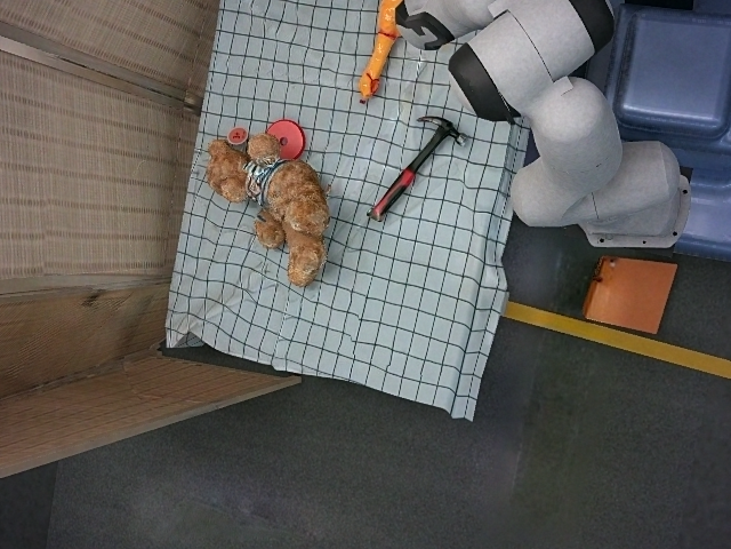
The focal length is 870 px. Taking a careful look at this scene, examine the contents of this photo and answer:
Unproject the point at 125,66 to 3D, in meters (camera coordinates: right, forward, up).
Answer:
(-0.551, 2.003, 0.475)

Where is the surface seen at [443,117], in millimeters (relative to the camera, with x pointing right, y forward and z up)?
(161, 1798, 323)

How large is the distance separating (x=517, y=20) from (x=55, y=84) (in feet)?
3.61

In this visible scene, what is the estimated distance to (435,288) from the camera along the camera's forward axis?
1.81m

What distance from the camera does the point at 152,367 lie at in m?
2.67

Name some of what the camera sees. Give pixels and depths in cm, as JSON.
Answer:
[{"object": "orange case", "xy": [624, 285], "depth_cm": 237.7}, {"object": "brown teddy bear", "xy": [263, 178], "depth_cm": 181.7}]

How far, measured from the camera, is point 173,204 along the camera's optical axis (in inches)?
86.99

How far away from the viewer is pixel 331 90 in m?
1.88

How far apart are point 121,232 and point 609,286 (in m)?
1.29

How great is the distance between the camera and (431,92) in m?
1.81

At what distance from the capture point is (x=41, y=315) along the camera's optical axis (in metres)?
1.84

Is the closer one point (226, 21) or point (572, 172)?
point (572, 172)

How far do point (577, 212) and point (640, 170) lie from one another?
0.11 metres

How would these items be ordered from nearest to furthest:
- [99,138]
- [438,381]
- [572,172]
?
[572,172] → [438,381] → [99,138]

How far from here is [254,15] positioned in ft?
6.34

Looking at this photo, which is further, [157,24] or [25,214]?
[157,24]

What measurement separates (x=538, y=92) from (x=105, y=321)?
4.693 ft

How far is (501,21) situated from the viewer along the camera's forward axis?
108.9cm
